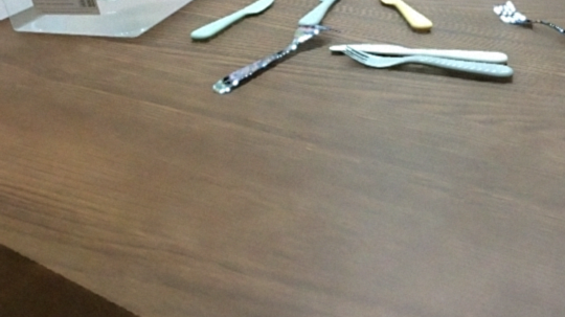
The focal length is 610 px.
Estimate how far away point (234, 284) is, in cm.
32.0
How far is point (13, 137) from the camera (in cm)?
47.0
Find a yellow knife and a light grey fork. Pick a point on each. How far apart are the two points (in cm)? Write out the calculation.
Yellow knife: at (419, 23), depth: about 66.3 cm
Light grey fork: at (437, 64), depth: about 55.7 cm
Difference in the image plane: about 5.7 cm
Depth difference = 66.3 - 55.7 = 10.6 cm
Straight-line distance = sqrt(difference in the image plane^2 + depth difference^2) = sqrt(5.7^2 + 10.6^2) = 12.0 cm
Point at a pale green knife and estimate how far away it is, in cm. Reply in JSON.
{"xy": [218, 27], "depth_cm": 67.1}
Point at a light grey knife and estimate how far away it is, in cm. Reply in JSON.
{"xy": [314, 14], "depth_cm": 70.1}
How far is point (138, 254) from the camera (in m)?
0.343
